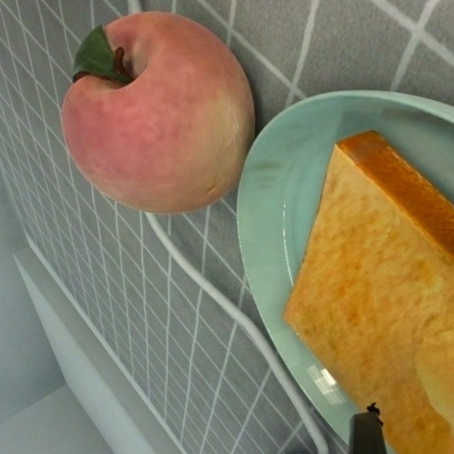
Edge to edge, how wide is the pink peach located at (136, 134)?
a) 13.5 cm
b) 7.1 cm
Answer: b) 7.1 cm
